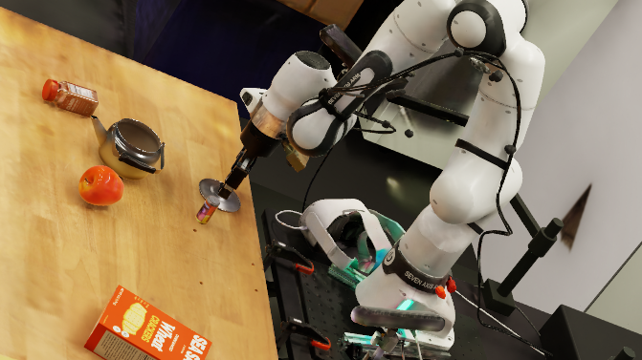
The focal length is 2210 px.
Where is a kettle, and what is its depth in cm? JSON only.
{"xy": [131, 156], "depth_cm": 425.7}
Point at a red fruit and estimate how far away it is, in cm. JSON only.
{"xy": [103, 188], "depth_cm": 412.3}
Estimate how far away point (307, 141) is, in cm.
417.2
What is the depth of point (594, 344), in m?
4.629
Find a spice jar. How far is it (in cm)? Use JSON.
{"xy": [72, 101], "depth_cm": 434.4}
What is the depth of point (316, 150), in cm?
418.1
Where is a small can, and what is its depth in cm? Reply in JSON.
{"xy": [214, 202], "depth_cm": 429.8}
